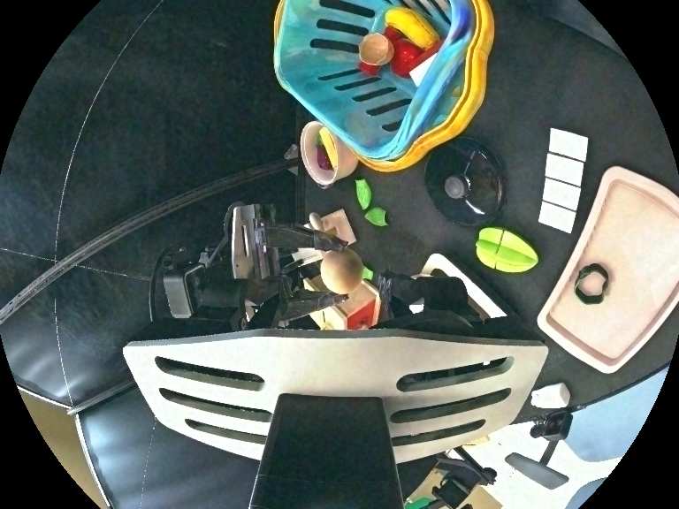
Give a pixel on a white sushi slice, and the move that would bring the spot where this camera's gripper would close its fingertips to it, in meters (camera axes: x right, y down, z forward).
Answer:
[567,190], offset (0.200, -0.075, -0.036)

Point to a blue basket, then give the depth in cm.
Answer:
(477,31), 7.9 cm

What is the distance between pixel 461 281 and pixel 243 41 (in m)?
0.473

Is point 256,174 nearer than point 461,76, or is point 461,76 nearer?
point 461,76

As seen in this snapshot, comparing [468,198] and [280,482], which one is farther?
[468,198]

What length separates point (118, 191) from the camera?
0.986 feet

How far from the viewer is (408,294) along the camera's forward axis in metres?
0.117

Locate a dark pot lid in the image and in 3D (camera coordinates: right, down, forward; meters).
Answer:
(471, 199), at (0.154, -0.064, 0.246)

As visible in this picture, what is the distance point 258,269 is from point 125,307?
542 mm

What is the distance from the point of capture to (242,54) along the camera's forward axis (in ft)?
0.961

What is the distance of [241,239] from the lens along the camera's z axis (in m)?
0.250

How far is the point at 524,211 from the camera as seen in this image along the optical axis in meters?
0.208

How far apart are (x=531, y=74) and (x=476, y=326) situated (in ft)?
0.812

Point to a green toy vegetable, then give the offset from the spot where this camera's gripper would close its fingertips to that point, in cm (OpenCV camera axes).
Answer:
(513, 248), offset (18.9, -2.5, 3.8)

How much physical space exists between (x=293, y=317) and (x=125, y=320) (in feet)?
2.026

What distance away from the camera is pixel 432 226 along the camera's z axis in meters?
0.332

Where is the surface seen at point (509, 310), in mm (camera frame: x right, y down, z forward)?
(218, 72, 249)

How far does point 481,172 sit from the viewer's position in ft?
0.730

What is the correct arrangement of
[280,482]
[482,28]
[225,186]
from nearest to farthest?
[280,482], [482,28], [225,186]

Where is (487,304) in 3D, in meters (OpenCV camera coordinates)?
(0.188, 0.064, 0.261)

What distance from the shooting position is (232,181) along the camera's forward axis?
45.0 centimetres
